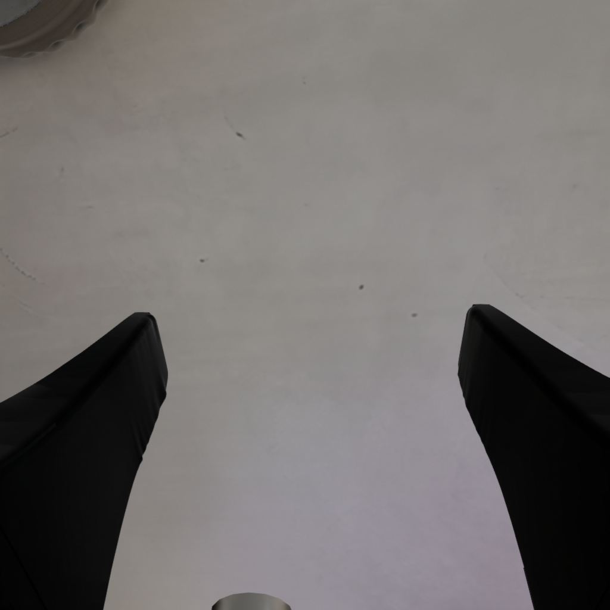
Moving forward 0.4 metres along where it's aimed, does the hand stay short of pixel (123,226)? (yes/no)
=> no
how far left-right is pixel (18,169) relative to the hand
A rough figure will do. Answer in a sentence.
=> To be in line with pixel (18,169), the fingertips should slide 0.19 metres to the left.
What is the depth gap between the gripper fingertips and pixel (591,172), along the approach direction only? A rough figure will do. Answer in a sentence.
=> Pixel (591,172) lies ahead of the gripper tips, along the gripper axis, by 0.16 metres.
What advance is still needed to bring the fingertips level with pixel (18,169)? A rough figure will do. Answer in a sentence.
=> Pixel (18,169) lies ahead of the gripper tips, along the gripper axis, by 0.21 metres.
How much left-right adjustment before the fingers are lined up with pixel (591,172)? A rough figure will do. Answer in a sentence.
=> Compared with the fingertips, pixel (591,172) sits off to the side by 0.16 metres to the right.
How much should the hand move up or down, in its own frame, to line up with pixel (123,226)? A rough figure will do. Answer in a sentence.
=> The up/down move of the end effector in its own frame that lines it up with pixel (123,226) is 0.04 metres down.
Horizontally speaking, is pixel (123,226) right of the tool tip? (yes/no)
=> no
